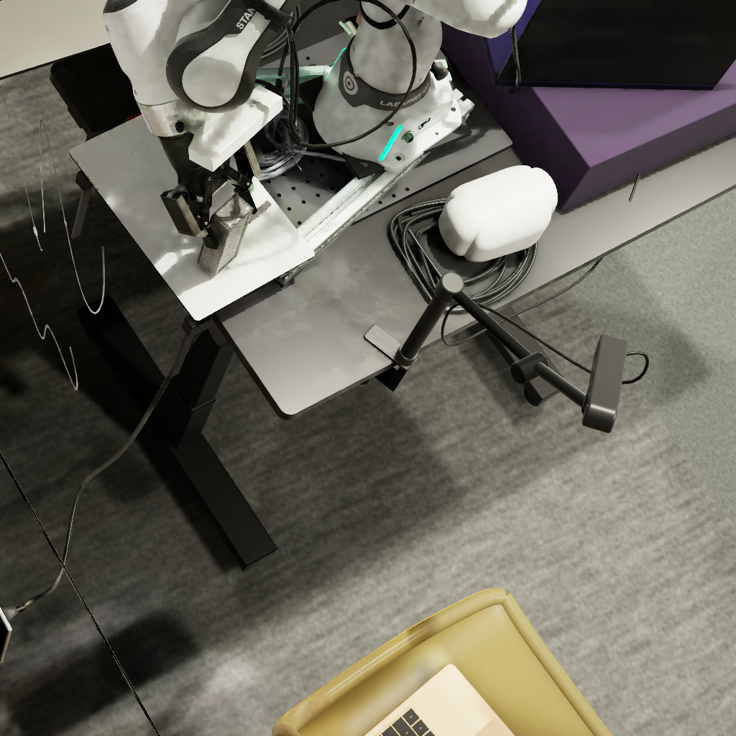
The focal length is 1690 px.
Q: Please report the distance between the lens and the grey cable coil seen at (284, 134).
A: 2.39 metres
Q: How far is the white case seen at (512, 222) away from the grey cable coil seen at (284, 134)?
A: 0.35 metres
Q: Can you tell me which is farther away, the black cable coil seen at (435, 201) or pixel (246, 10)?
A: The black cable coil seen at (435, 201)
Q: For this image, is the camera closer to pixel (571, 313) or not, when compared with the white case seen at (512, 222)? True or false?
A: False
